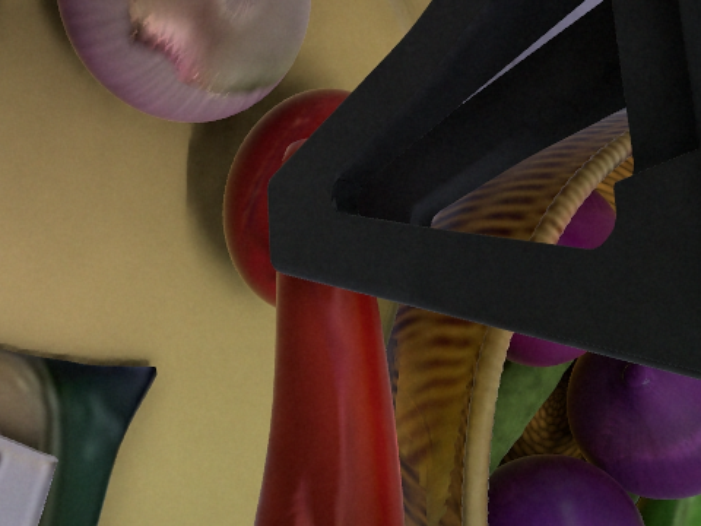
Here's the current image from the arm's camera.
Comparing how far pixel <314, 348> and pixel <246, 288> are from the camera, the nearer is pixel <314, 348>.
Looking through the camera, pixel <415, 501> is about 34.9 cm away.
The distance from the camera to pixel <92, 81> is 30.9 cm.
The distance from the camera to pixel <514, 145> comes out to 14.7 cm.
Pixel <516, 387> sits 39.7 cm from the camera.
From pixel <516, 387> to pixel <92, 81> it is 20.1 cm.
The estimated depth of pixel <82, 462> from the camera is 30.6 cm.
